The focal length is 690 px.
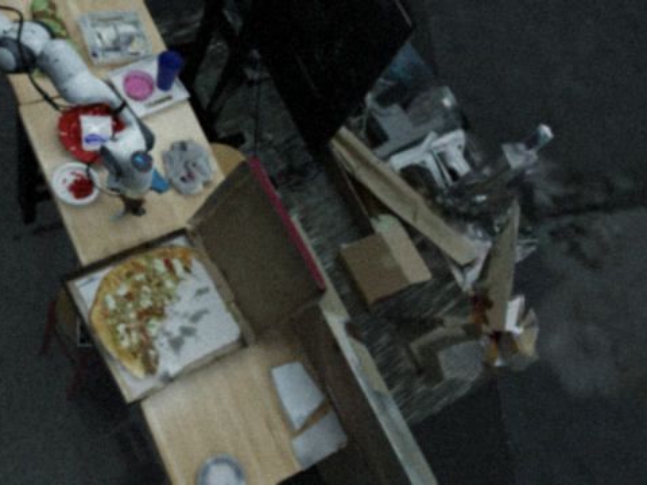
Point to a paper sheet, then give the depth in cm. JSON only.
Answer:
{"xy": [326, 427], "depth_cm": 233.4}

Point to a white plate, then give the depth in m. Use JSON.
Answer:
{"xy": [66, 170], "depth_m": 2.308}

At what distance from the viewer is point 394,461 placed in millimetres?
2050

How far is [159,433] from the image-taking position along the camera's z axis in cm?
212.6

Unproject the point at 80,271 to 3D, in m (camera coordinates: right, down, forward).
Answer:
(-0.778, 0.093, 2.185)

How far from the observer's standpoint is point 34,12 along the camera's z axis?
8.104ft

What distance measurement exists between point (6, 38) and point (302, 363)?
1368 millimetres

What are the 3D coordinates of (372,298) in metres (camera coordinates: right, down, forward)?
(0.250, 0.285, 3.522)

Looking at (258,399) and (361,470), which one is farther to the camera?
(361,470)

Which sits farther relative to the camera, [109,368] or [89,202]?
[89,202]

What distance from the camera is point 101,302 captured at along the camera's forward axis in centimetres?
218.7

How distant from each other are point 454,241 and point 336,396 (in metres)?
1.652

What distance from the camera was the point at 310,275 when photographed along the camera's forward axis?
6.799ft

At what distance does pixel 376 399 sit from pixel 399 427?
10.4 cm

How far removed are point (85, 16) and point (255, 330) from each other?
1.332 metres

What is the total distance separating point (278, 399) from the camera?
2300 mm

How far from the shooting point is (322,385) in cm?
246.4

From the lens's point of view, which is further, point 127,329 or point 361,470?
point 361,470

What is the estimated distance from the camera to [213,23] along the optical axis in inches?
125.27

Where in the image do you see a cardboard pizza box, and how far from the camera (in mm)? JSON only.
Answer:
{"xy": [271, 255], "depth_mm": 2177}
